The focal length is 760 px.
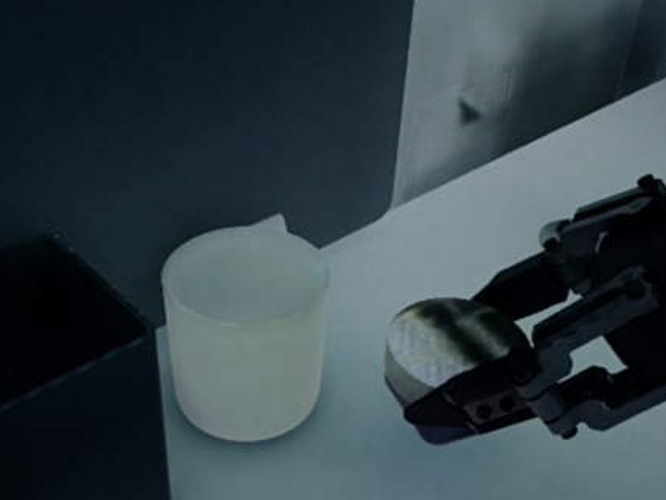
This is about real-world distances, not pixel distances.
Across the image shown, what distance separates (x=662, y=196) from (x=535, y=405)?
0.10m

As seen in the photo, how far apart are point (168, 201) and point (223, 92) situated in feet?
0.20

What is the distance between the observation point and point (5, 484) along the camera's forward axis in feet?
0.83

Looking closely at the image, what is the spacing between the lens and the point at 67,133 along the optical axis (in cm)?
32.4

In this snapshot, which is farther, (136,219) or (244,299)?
(244,299)

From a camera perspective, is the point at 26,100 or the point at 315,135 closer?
the point at 26,100

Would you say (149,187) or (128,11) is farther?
(149,187)

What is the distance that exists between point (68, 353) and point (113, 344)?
60 millimetres

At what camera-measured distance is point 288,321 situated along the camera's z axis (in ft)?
1.10

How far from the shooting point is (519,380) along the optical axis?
260mm

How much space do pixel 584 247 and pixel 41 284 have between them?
9.18 inches

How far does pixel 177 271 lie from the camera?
0.38 metres

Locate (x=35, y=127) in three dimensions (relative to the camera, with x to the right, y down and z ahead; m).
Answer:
(-0.125, -0.052, 0.312)

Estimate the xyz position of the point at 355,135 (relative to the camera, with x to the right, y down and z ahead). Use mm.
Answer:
(13, -71, 465)

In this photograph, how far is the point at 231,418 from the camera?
36.4 centimetres

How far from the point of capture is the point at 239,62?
1.228 feet

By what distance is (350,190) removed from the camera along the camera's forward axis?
487mm
